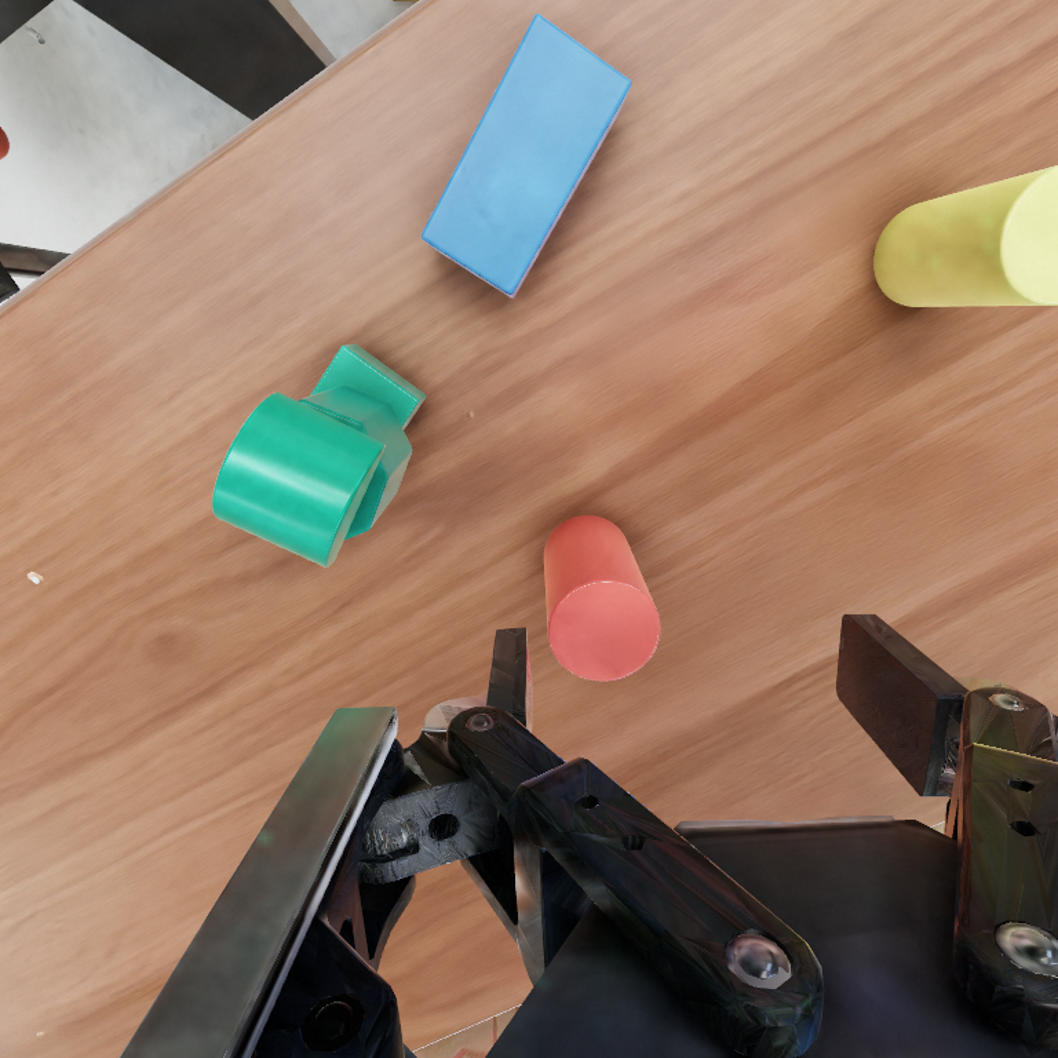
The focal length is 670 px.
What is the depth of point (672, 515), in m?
0.231
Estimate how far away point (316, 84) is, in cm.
19.4
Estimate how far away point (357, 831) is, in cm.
9.0
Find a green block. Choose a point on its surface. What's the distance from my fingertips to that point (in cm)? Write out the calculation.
Where the fingertips would meet: pixel (676, 643), depth ≈ 16.4 cm
Green block: pixel (383, 385), depth ≈ 20.3 cm
Ahead = object depth - fingertip depth = 20.3 - 16.4 = 3.9 cm
Right of the fingertips ≈ -8.0 cm
Down from the fingertips ≈ -7.2 cm
Straight-line distance = √(ahead² + right² + down²) = √(3.9² + (-8.0)² + (-7.2)²) = 11.4 cm
